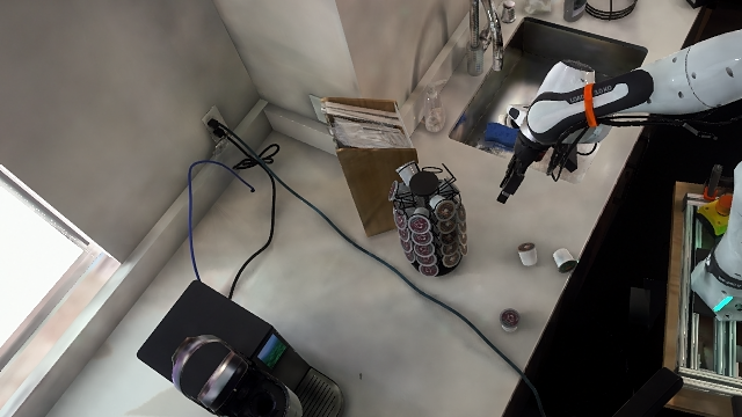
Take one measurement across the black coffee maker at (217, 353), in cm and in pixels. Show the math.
Real span ≈ 35.5 cm
Edges: (163, 317), (302, 410)
Span in pixels = √((302 − 163)² + (410 − 317)²) = 167 px
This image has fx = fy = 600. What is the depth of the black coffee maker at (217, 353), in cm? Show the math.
Distance = focal length × real span / span in pixels = 600 × 35.5 / 167 = 127.5 cm
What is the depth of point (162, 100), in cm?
154.9
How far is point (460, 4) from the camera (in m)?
1.852
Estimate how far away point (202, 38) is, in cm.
158.3
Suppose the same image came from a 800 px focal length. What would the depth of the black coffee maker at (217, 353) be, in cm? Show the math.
Distance = focal length × real span / span in pixels = 800 × 35.5 / 167 = 170.1 cm
